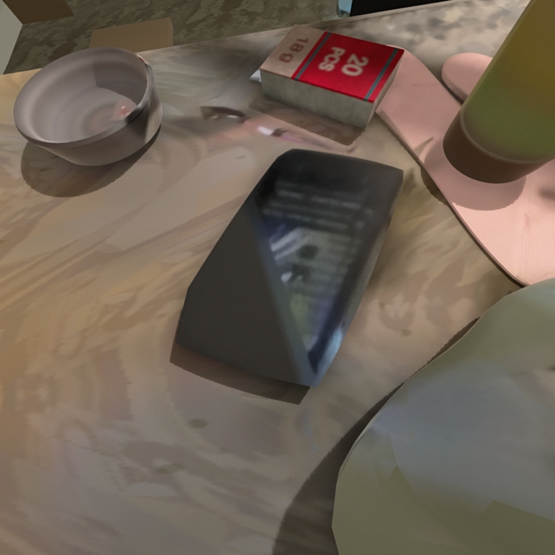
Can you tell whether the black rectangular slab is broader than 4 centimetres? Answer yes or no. yes
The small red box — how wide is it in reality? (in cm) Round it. Probably around 6 centimetres.
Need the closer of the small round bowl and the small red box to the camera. the small red box
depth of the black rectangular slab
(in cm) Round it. Somewhere near 10 centimetres.
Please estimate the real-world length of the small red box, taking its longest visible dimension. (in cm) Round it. Looks like 9 centimetres.
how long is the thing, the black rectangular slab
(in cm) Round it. My estimate is 14 centimetres.
